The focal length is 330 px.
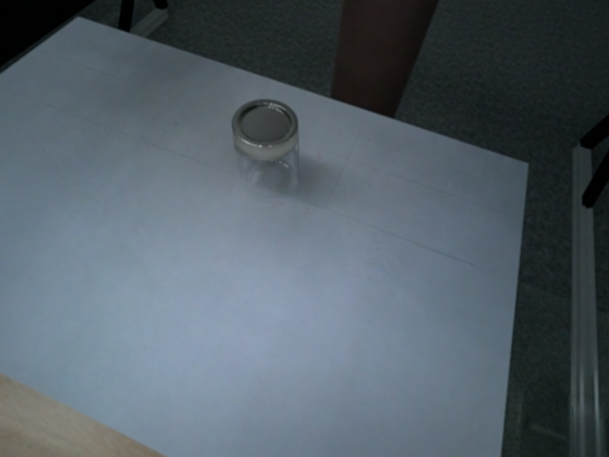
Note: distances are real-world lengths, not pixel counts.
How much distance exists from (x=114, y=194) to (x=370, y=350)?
0.368m

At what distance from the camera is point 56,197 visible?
0.420m

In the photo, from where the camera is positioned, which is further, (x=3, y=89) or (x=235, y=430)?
(x=3, y=89)

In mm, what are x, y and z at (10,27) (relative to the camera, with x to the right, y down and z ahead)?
(-1072, -734, 1222)

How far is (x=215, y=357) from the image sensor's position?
34.0 cm

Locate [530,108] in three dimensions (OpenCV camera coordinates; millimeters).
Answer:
(1000, -528, 1428)

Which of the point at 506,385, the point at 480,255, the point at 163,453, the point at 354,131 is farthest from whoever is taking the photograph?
the point at 354,131

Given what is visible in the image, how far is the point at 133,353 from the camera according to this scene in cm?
33.9

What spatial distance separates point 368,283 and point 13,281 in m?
0.397

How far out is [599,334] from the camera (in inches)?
38.24

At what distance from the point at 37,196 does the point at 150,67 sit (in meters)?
0.268

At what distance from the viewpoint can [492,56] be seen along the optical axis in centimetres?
159.2

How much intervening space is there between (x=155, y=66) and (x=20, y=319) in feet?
1.357

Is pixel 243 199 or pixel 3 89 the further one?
pixel 3 89

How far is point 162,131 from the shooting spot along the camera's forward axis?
0.480m

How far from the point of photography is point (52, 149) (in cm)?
45.5

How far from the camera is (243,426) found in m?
0.313
